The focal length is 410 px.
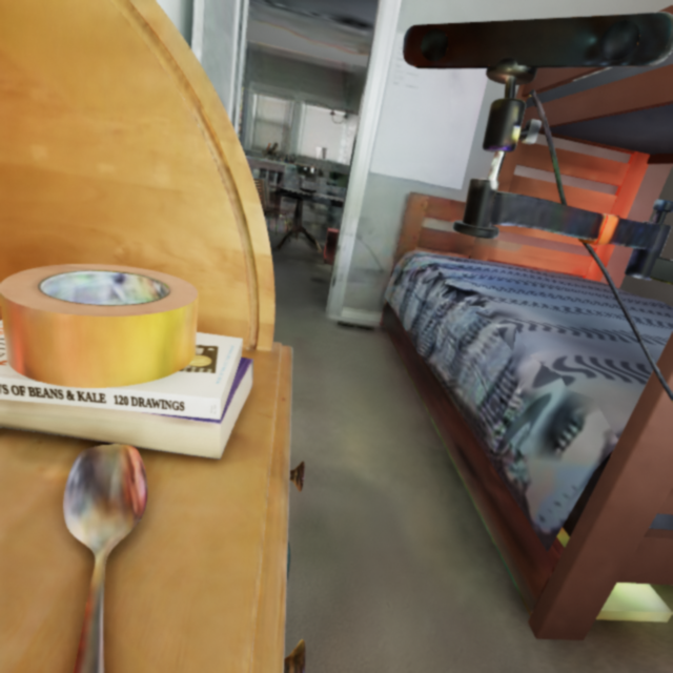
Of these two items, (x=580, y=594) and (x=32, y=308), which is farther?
(x=580, y=594)

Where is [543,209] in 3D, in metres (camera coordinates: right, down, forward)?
(0.177, -0.108, 0.351)

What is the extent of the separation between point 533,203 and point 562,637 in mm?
1095

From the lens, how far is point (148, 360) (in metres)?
0.259

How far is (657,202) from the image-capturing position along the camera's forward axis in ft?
1.386

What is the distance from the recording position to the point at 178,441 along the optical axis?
270 mm

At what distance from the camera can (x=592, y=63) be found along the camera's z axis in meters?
0.266

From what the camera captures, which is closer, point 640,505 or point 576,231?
point 576,231

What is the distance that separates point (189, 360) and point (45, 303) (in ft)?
0.307

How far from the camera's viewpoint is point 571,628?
958mm

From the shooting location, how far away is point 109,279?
0.315 m

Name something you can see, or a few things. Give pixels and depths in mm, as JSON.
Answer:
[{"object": "orange tape roll", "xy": [157, 328], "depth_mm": 256}, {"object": "metal spoon", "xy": [111, 486], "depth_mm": 232}, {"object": "white book", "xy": [224, 355], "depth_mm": 319}]

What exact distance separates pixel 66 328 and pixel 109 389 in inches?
1.73

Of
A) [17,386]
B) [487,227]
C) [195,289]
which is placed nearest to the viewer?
[17,386]

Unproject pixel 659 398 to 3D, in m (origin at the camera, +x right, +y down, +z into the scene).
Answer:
(0.581, 0.111, 0.737)

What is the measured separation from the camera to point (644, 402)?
0.767 m

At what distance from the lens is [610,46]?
258 mm

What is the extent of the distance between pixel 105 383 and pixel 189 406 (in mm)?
51
